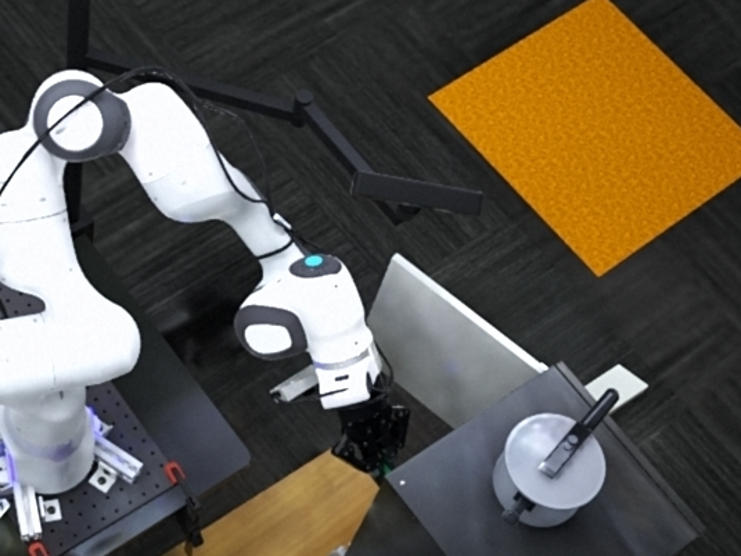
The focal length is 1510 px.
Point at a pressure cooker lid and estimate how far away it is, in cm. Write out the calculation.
Position in the image: (553, 469)
Endpoints: (556, 414), (587, 501)
Size in pixels = √((587 − 556)² + (501 − 414)²) = 92 px
True size ≈ 11.8 cm
Distance = focal length × true size / size in pixels = 1510 × 11.8 / 92 = 193.7 cm
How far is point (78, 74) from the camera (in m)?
1.970
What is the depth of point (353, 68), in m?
3.693
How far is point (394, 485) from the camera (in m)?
1.922
